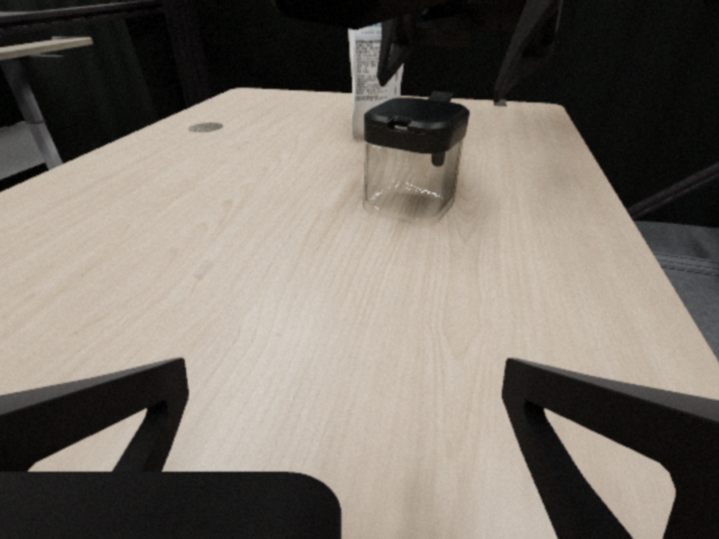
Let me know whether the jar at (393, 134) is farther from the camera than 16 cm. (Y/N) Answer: Y
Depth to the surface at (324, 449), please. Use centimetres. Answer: 18.2 cm
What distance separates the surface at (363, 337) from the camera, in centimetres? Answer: 23.9 cm
